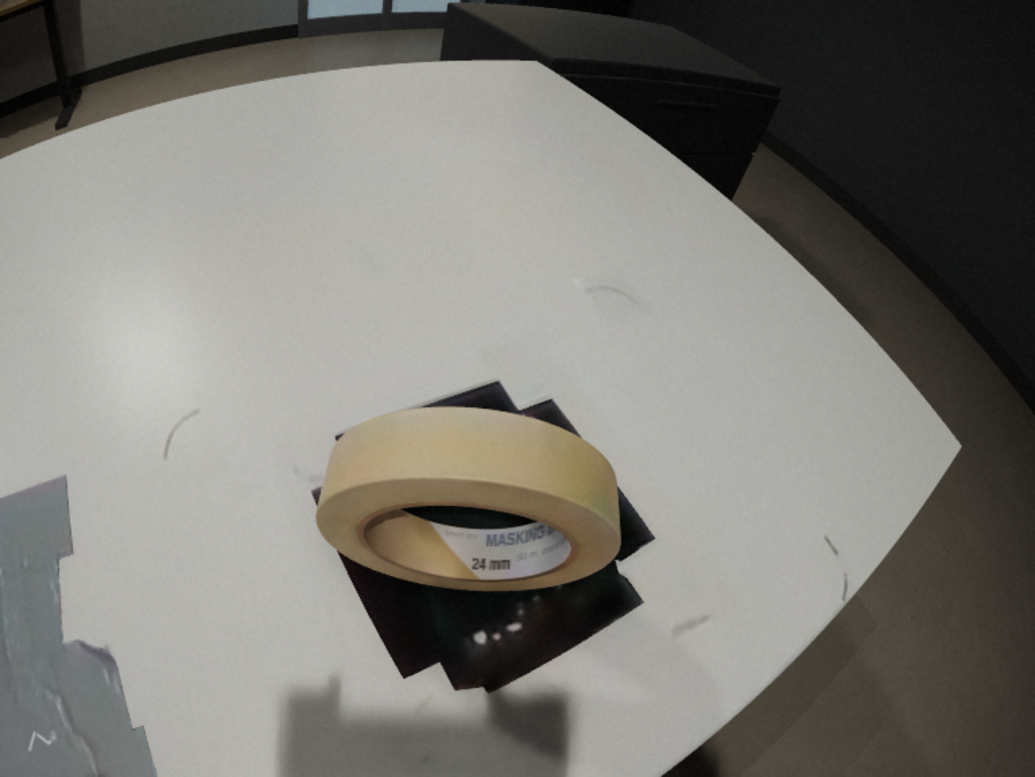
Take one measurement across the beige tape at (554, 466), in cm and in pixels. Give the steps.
Actual span ≈ 9.6 cm
Edges: (319, 499), (618, 499)
Apparent span = 618 - 319 = 299 px
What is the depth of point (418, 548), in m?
0.213
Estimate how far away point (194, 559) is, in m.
0.206
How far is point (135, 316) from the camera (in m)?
0.282
